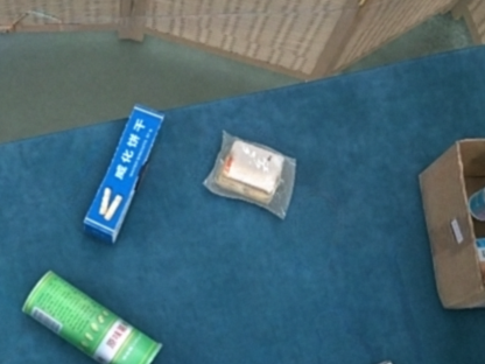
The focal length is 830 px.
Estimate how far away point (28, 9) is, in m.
2.008
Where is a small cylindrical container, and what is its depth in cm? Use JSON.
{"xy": [482, 204], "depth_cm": 127.6}
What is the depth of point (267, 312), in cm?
126.1
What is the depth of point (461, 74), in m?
1.403
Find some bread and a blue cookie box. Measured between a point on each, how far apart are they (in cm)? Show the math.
Bread: pixel (258, 168), depth ≈ 125.6 cm
Blue cookie box: pixel (118, 200), depth ≈ 122.2 cm
Difference in the image plane ≈ 21.5 cm
Depth difference = 125.6 − 122.2 = 3.4 cm
Distance = √(difference in the image plane² + depth difference²) = √(21.5² + 3.4²) = 21.8 cm
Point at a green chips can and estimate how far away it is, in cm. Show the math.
Position in the image: (91, 333)
Edge pixels: (33, 288), (144, 363)
Size in pixels = √((144 − 33)² + (363 − 288)²) = 134 px
Physical size ≈ 18.6 cm
Depth = focal length × physical size ÷ size in pixels = 830 × 18.6 ÷ 134 = 115.2 cm
